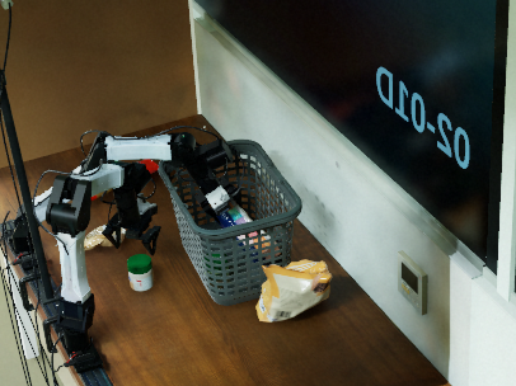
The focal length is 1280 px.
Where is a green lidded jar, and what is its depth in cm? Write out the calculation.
Location: (144, 279)
Opposite edges: (129, 282), (153, 278)
Apparent span = sqrt((153 - 129)**2 + (282 - 278)**2) = 24 px
Actual span ~ 6.6 cm
Distance = focal length * actual span / apparent span = 1280 * 6.6 / 24 = 352.0 cm
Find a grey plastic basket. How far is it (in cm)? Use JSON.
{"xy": [244, 276], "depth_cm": 353.3}
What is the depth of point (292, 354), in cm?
328.1
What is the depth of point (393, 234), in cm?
321.8
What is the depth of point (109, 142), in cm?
349.0
